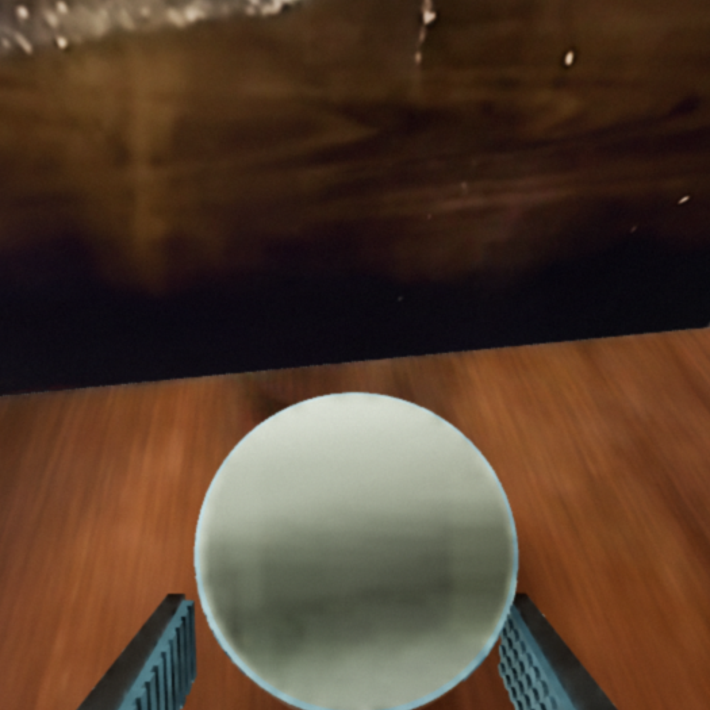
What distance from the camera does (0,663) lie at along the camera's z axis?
0.604 ft

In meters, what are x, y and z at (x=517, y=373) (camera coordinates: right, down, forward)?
(0.098, 0.012, 0.283)

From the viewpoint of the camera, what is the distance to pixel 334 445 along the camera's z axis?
122 mm

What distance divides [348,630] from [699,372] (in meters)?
0.287

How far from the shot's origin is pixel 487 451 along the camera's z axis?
0.249m

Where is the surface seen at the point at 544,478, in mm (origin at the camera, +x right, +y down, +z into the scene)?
(97, 64, 239)

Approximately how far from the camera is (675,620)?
0.197m

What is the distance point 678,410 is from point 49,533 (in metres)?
0.338

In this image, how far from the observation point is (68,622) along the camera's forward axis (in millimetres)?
194

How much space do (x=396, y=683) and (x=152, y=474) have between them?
18.9cm

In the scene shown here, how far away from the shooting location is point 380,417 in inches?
5.05

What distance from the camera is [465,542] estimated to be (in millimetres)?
106

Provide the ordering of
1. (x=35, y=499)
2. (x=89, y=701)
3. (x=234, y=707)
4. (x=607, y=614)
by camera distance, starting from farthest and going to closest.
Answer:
1. (x=35, y=499)
2. (x=607, y=614)
3. (x=234, y=707)
4. (x=89, y=701)

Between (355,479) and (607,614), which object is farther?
(607,614)

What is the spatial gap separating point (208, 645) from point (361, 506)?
0.427 ft

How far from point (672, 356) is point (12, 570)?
377mm

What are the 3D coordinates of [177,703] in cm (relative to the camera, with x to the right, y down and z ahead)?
(-4.3, 8.5, 11.0)

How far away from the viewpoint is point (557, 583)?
8.10 inches

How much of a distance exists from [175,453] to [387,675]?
18.8 centimetres

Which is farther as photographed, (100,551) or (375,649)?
(100,551)

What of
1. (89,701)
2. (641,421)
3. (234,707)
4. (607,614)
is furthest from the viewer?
(641,421)

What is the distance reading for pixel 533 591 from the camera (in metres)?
0.203

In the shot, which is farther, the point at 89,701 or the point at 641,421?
the point at 641,421
